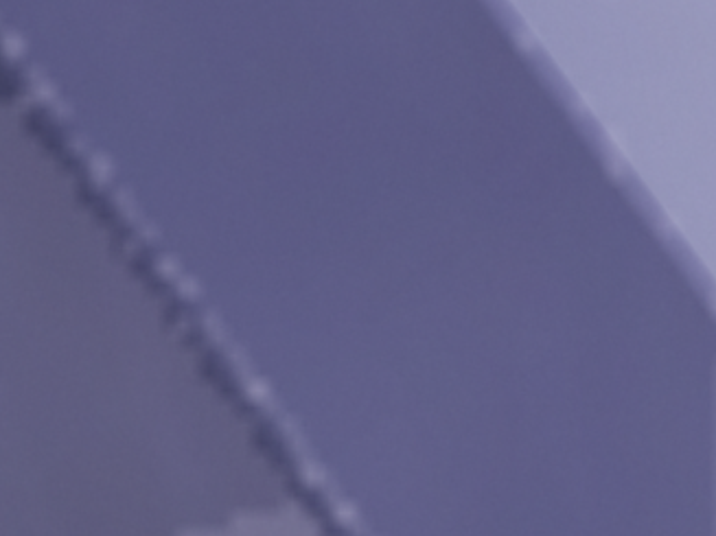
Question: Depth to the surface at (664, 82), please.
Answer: Estimated at 47.7 centimeters.

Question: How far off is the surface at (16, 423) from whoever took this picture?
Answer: It's about 47.3 centimeters away.

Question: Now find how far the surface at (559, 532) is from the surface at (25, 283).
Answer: Just about 5.5 centimeters.

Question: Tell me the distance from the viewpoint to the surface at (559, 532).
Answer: Maybe 45.1 centimeters.

